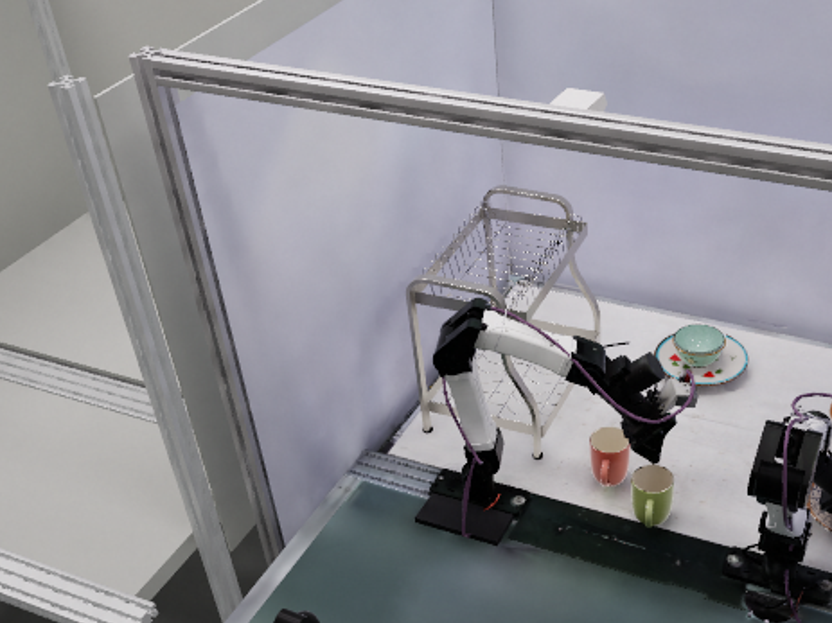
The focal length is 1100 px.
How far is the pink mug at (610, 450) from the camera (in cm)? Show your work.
Physical span ≈ 11.9 cm
Edges: (610, 427), (610, 486)
Span in the image = 486 - 427 = 59 px
Distance from the camera = focal length * physical span / span in the image = 1100 * 11.9 / 59 = 221.9 cm
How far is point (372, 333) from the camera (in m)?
2.298
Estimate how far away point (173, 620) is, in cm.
299.8
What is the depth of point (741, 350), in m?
2.547
